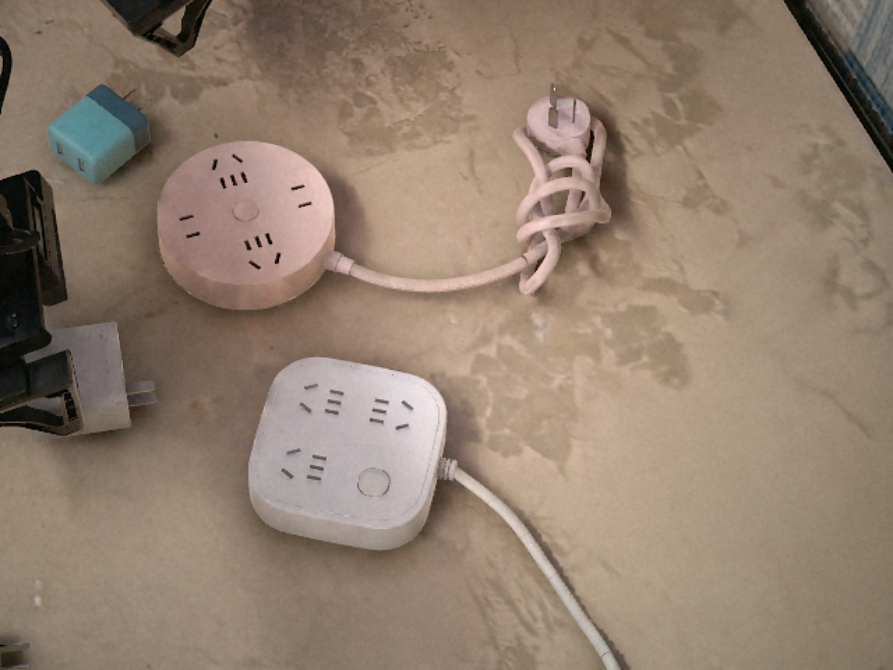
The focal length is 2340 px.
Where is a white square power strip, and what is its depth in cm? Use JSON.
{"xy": [371, 494], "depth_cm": 123.0}
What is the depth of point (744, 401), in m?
1.306
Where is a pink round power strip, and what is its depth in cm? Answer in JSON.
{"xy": [249, 201], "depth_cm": 132.8}
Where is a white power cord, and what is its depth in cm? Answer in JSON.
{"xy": [585, 627], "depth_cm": 122.0}
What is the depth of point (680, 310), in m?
1.337
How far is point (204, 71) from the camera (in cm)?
141.7
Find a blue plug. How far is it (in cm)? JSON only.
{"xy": [105, 136], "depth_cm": 135.6}
